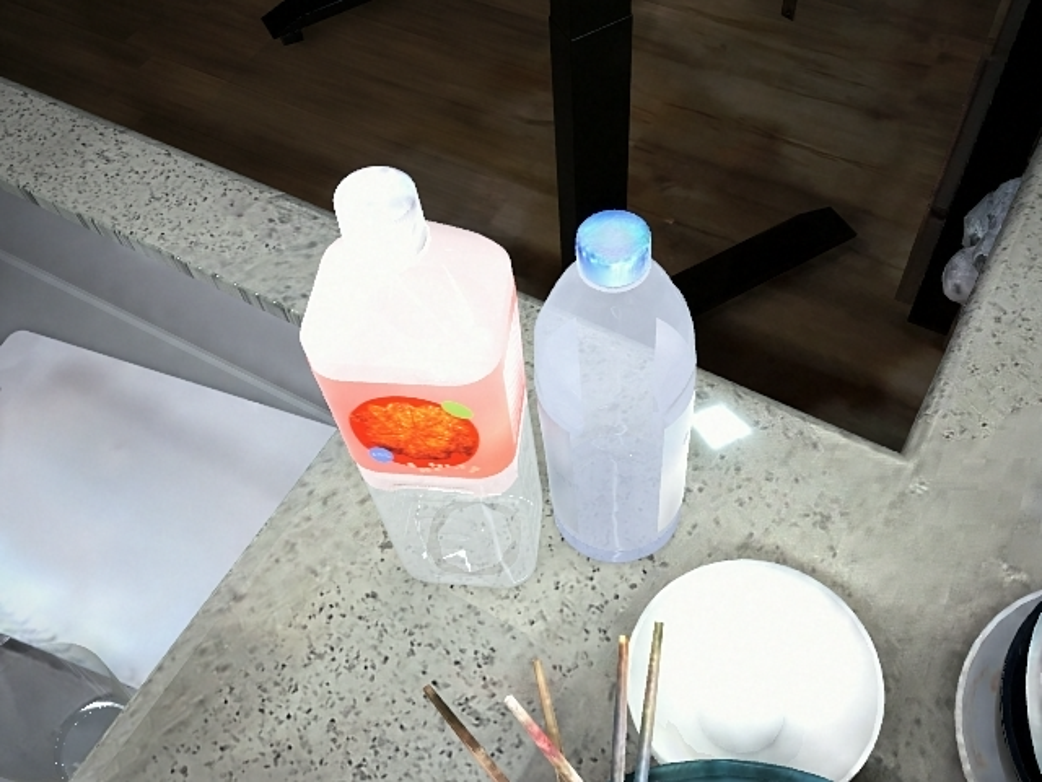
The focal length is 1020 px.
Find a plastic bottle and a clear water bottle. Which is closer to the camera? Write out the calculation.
Plastic bottle: pixel (451, 406), depth ≈ 44.0 cm
Clear water bottle: pixel (614, 502), depth ≈ 55.1 cm
Comparison: 44.0 < 55.1
Answer: plastic bottle
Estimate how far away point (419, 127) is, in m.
2.096
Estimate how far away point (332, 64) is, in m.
2.228
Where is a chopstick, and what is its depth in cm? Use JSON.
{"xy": [647, 743], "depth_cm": 44.6}
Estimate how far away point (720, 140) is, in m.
2.004
